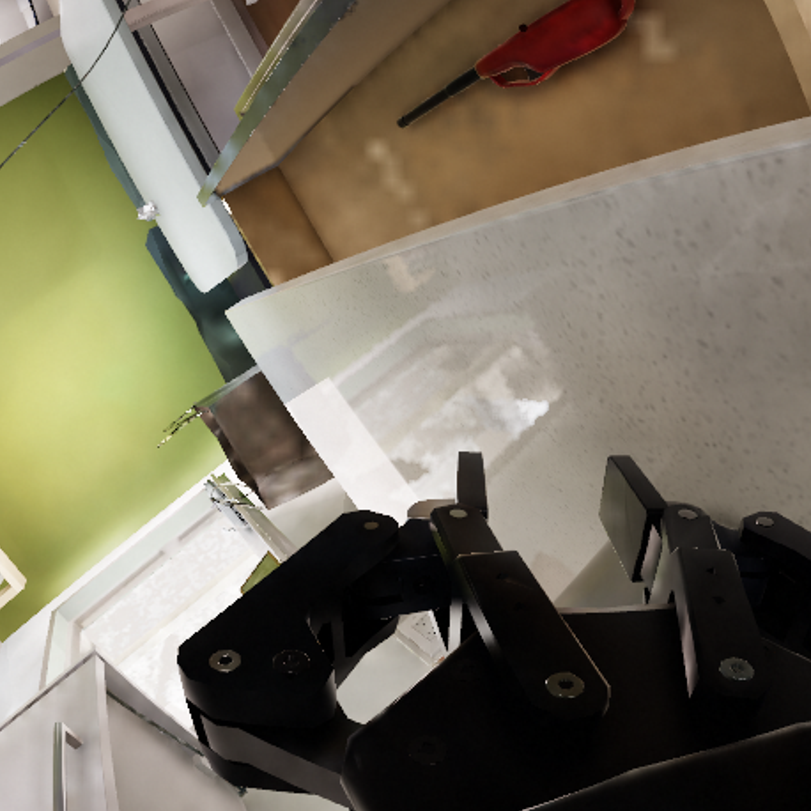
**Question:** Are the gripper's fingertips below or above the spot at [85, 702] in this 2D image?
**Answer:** above

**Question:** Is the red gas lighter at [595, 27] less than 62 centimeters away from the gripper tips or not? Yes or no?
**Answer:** yes

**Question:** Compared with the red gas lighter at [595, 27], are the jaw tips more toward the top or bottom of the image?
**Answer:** bottom

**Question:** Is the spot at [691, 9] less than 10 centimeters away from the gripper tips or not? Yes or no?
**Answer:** no

